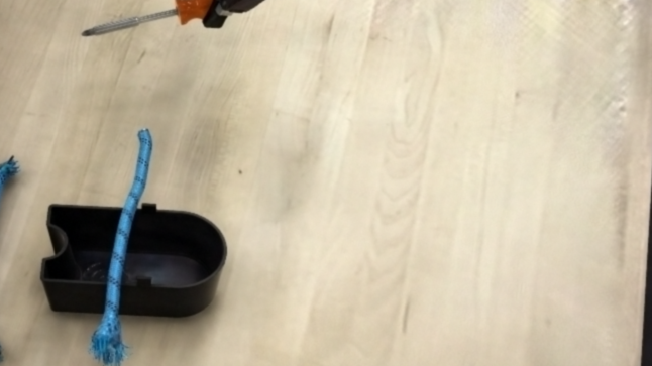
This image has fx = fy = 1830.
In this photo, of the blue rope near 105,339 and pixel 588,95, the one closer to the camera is the blue rope near 105,339.
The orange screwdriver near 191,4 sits 1.93 m from the camera.
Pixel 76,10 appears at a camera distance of 2.04 m.
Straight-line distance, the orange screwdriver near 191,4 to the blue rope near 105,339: 0.43 m.
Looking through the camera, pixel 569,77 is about 2.05 m away.
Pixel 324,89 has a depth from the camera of 2.00 m.
